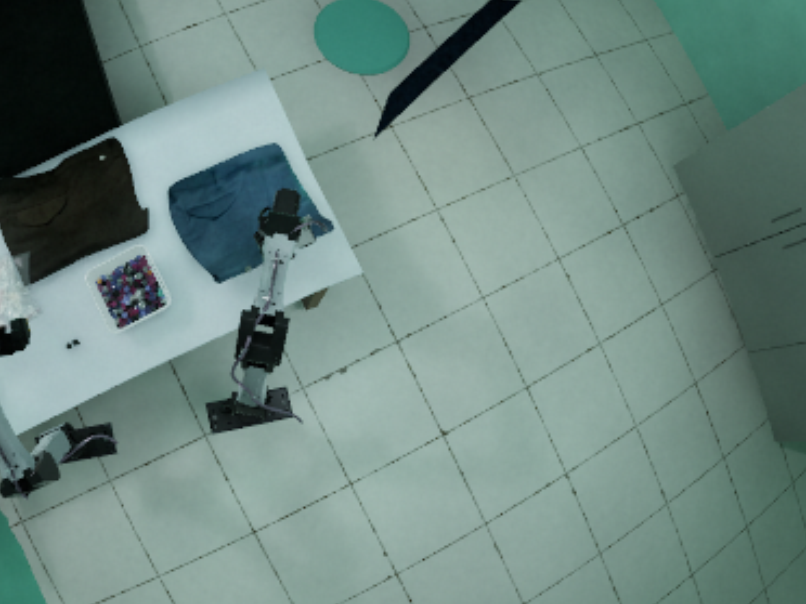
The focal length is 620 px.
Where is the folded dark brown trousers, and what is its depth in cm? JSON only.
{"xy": [61, 217], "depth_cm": 154.6}
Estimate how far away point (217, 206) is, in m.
1.597
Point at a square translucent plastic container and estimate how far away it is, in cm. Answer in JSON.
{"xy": [135, 252], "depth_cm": 153.0}
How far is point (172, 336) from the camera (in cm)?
156.1
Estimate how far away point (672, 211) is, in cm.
215.7
